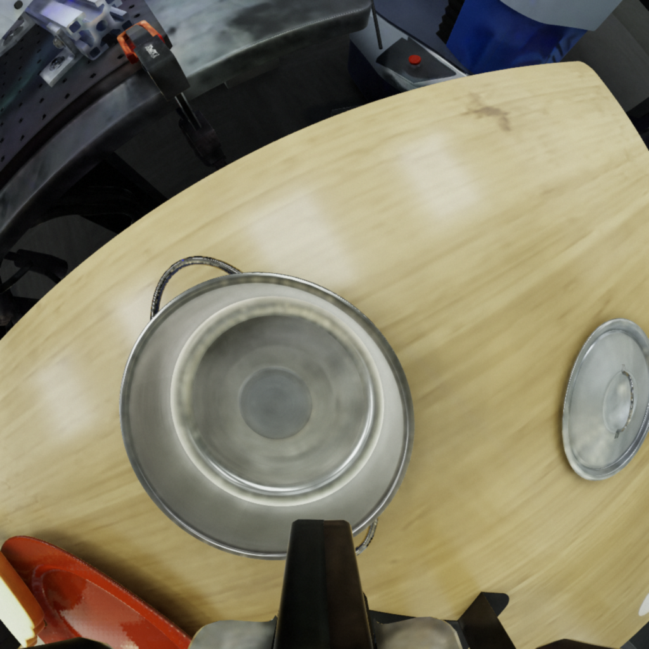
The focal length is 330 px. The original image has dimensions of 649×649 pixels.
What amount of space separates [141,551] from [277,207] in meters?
0.250

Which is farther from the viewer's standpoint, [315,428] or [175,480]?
[315,428]

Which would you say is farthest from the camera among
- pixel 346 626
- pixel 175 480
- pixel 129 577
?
pixel 129 577

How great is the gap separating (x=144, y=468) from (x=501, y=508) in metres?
0.210

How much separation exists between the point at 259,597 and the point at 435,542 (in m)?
0.125

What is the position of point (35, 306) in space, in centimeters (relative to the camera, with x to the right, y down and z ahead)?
(-21.0, -1.3, 17.4)

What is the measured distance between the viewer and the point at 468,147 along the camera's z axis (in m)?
0.178

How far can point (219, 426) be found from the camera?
17.1 cm

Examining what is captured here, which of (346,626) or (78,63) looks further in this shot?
(78,63)

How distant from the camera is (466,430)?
0.172 metres

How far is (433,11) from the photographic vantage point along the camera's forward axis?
55.5 cm

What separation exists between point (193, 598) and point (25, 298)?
0.331 metres

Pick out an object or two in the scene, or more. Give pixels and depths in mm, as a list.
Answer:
- steel pot lid (601, 419): 163 mm

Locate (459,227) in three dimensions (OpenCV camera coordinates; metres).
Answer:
(0.079, -0.057, 0.176)

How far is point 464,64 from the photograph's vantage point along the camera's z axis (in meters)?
0.542

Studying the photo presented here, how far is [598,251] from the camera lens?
17.6 cm

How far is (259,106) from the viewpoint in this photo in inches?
35.06

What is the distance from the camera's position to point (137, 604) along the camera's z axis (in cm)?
14.6
